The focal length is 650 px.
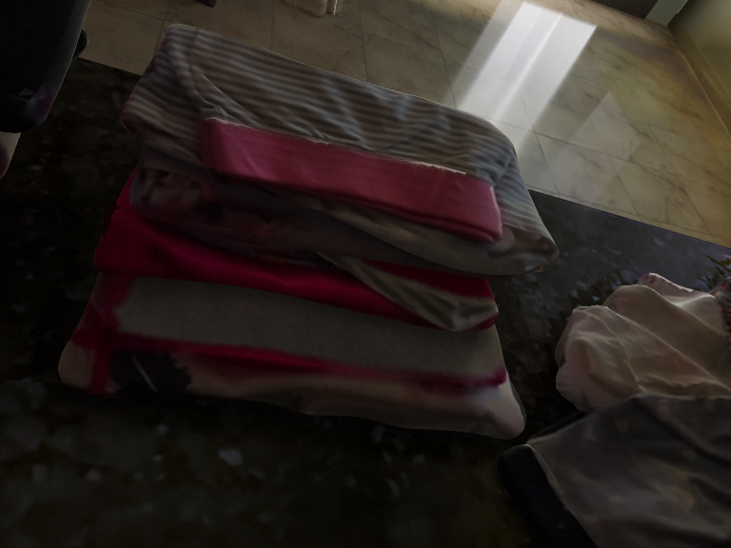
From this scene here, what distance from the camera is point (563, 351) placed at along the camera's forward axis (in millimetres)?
392

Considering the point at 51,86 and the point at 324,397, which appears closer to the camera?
the point at 51,86

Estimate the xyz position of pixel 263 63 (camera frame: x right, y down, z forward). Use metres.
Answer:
(-0.058, -0.119, 0.367)

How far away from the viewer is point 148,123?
30.1 centimetres

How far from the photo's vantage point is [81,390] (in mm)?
280

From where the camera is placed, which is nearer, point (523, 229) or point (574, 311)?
point (523, 229)

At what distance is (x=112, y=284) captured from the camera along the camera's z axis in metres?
0.300

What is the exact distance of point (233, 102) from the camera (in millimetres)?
330

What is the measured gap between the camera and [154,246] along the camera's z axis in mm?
297

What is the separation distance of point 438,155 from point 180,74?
0.473 ft

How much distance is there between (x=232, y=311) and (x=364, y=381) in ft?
0.235

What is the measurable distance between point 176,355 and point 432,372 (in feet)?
0.415

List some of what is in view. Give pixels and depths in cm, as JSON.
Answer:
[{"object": "pale pink shirt", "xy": [676, 341], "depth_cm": 40.7}]

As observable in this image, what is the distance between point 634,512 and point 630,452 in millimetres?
43

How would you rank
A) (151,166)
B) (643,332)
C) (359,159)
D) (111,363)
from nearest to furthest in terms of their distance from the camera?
(111,363)
(151,166)
(359,159)
(643,332)

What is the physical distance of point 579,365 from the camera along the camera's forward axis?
14.96 inches

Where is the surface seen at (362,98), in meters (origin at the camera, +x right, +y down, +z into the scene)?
(-0.002, -0.102, 0.381)

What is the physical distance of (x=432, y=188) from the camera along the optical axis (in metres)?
0.341
